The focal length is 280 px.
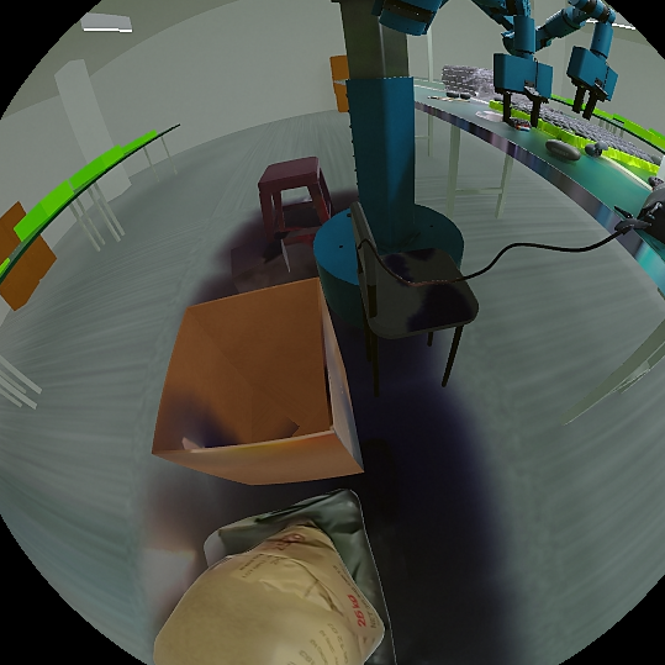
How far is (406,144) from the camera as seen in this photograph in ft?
2.112

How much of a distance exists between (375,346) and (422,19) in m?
0.664

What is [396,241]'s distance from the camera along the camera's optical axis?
88.1cm

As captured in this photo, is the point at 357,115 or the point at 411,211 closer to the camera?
the point at 357,115

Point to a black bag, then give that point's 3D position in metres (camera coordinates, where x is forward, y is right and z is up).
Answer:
(649, 221), at (0.148, 0.368, 0.124)

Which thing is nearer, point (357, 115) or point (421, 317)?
point (421, 317)

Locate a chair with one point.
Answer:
(429, 305)

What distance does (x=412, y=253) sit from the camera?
2.173 ft

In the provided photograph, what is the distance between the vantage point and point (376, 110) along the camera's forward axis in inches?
21.33

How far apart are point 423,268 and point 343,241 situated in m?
0.431

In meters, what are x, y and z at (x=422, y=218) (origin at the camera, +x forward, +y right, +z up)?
(0.996, 0.353, 0.448)

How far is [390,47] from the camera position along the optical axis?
0.404 meters

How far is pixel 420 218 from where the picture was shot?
39.27 inches

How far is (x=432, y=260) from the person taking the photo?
63.6cm

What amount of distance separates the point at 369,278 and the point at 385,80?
51.0cm

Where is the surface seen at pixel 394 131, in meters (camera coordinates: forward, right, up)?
(0.583, 0.154, 0.526)

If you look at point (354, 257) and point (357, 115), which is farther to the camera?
point (354, 257)

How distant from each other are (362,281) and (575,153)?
0.526 metres

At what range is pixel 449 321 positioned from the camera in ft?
1.741
